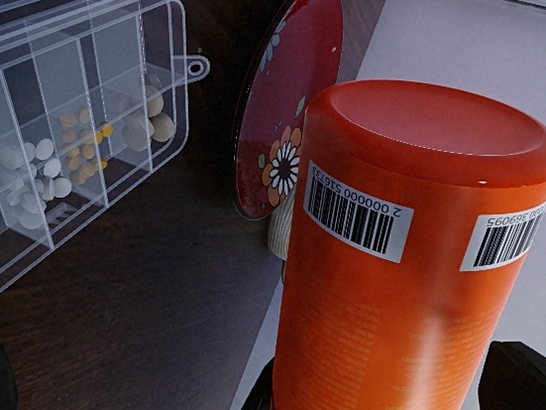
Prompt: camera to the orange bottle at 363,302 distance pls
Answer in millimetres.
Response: 95mm.

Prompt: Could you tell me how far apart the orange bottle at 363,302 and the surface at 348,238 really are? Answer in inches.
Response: 0.5in.

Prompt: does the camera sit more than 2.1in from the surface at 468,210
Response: Yes.

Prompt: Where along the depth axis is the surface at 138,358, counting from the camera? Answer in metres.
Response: 0.292m.

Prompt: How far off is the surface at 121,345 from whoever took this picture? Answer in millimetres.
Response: 267mm.

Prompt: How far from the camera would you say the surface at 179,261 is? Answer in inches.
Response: 11.6in.

